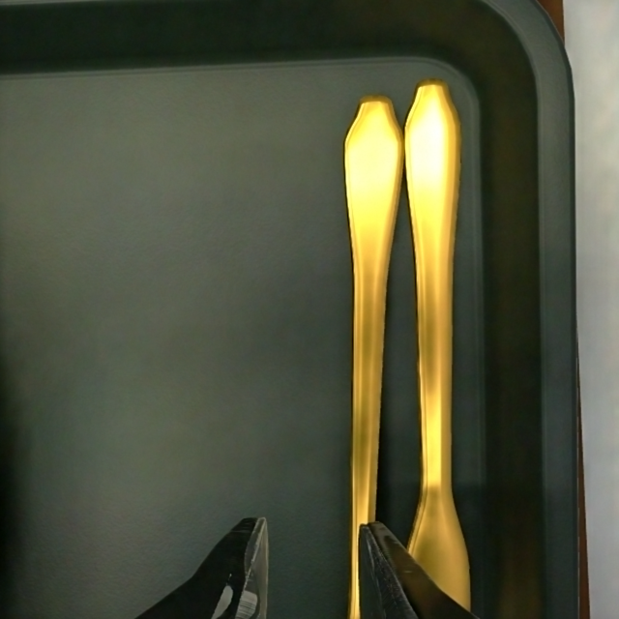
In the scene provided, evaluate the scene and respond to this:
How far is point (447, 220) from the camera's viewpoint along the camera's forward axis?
17.3cm

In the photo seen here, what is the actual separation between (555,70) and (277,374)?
9.2cm

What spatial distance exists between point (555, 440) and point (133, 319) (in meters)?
0.101

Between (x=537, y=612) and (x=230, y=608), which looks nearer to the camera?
(x=230, y=608)

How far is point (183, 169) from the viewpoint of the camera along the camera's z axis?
177 millimetres

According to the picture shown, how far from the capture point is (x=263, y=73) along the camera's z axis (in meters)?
0.174

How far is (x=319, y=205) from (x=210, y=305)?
0.116 feet

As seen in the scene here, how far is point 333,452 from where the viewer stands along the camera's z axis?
181 millimetres

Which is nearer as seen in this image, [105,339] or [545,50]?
[545,50]

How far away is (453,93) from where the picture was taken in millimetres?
173

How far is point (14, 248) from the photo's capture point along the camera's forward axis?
18.0 cm

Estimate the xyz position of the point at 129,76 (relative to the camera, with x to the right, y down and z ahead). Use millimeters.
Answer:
(-43, -55, 176)

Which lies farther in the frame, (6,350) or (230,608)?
(6,350)

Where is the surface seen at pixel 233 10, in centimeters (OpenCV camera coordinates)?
(-1.7, -6.5, 16.2)

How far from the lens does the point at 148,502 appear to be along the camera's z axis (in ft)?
0.601

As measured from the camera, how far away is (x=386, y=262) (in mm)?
174

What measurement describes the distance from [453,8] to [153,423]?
4.64 inches
